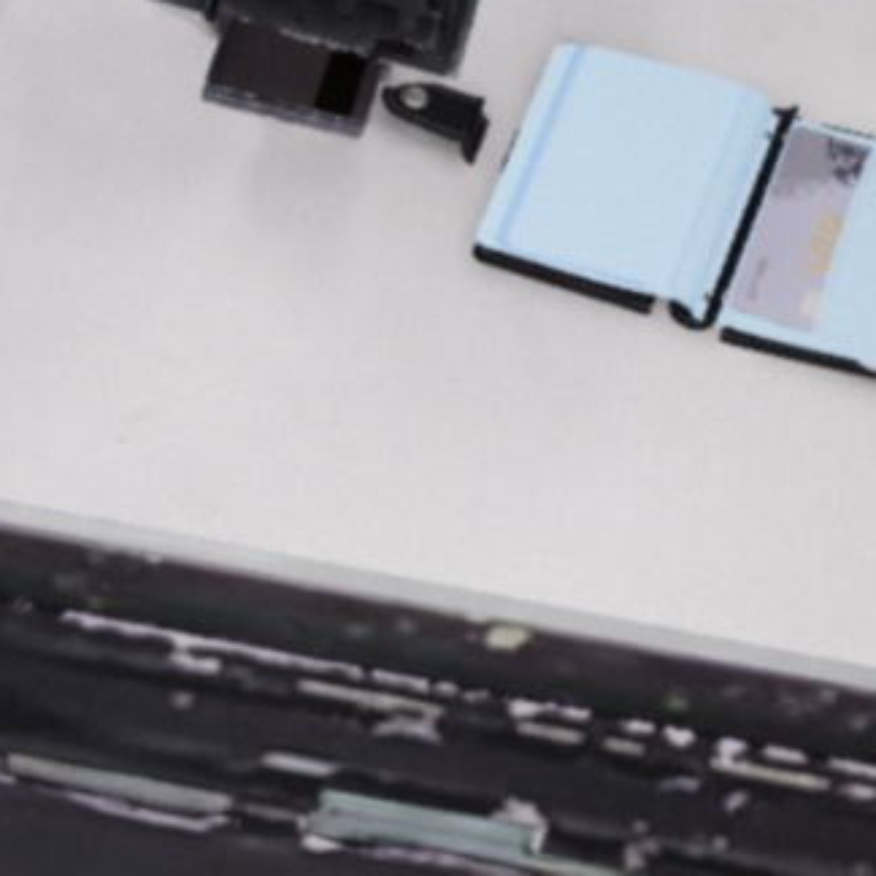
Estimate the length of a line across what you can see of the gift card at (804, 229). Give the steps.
Physical size ≈ 2.7 cm
Opposite edges: (760, 215), (837, 240)
Apparent size = sqrt((837 - 760)^2 + (240 - 215)^2) = 81 px
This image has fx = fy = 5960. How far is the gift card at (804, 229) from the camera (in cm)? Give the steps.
Depth = focal length * physical size / apparent size = 5960 * 2.7 / 81 = 198.7 cm
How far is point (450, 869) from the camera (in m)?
1.845
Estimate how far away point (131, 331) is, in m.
1.966
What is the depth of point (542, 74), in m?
2.050
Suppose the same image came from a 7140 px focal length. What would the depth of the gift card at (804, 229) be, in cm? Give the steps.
Depth = focal length * physical size / apparent size = 7140 * 2.7 / 81 = 238.0 cm
